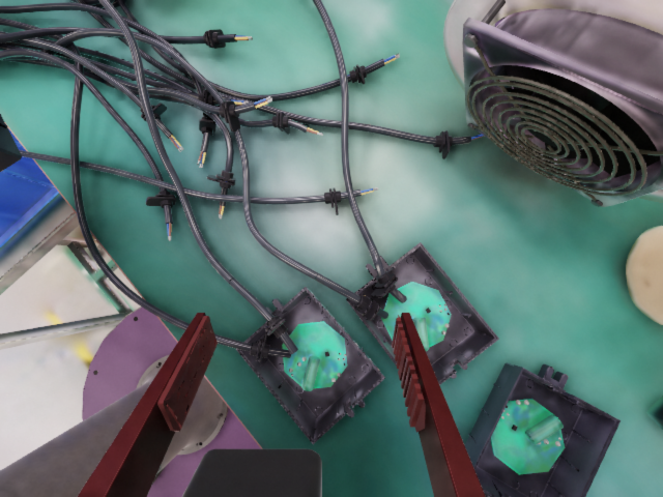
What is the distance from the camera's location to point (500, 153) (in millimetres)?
241

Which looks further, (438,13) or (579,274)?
(438,13)

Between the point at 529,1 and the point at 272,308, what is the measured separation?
0.801 feet

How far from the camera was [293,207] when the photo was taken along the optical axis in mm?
247

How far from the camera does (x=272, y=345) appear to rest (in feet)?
0.768

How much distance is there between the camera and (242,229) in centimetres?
24.8

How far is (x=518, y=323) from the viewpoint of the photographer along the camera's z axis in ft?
0.743

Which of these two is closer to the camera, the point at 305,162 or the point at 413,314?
the point at 413,314

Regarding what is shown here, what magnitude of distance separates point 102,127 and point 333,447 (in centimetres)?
36.1

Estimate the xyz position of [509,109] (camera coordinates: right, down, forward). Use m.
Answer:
(0.104, -0.081, 0.160)

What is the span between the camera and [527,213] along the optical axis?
0.234 meters

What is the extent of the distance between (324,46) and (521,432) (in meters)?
0.370

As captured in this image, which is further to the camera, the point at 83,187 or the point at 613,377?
the point at 83,187

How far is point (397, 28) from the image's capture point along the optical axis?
0.258m

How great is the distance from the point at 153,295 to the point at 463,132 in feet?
1.028

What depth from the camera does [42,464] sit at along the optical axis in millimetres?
379

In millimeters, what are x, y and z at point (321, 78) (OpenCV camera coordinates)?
(-9, -160, 257)
